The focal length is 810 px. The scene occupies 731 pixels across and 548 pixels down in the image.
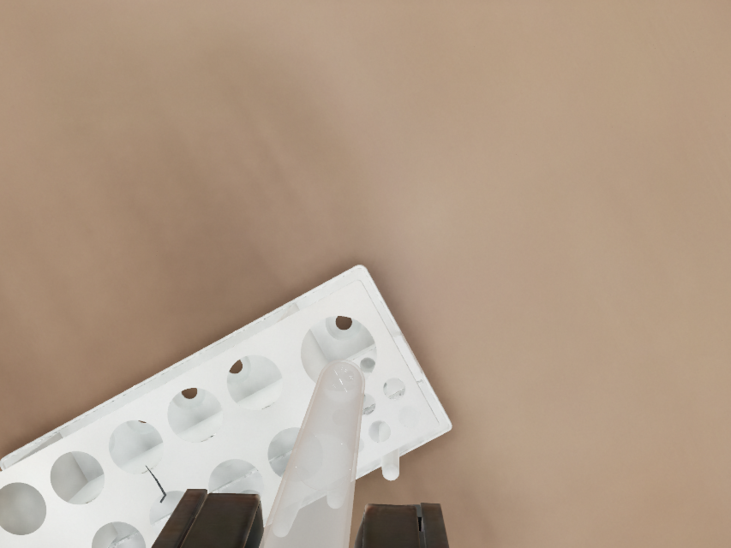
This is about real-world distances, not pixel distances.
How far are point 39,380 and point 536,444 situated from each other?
10.66 inches

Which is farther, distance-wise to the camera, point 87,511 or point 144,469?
point 144,469

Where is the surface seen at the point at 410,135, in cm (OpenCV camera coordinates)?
(2.4, -7.2, 42.4)

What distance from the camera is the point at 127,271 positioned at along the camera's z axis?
43.2 centimetres

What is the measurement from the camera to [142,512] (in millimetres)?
341

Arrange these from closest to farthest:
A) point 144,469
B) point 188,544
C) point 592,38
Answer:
1. point 188,544
2. point 144,469
3. point 592,38

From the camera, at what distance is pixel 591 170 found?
16.67 inches

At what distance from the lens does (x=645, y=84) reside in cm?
41.9

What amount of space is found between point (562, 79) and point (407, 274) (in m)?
0.129

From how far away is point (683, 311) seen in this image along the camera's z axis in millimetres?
428

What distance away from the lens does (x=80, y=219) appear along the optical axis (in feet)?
1.412

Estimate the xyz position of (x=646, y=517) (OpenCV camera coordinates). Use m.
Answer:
(0.151, 0.131, 0.437)

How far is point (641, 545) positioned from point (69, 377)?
322 mm

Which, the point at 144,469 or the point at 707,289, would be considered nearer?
the point at 144,469

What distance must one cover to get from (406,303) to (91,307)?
0.557ft

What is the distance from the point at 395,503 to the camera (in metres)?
0.439

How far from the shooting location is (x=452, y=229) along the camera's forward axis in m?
0.427
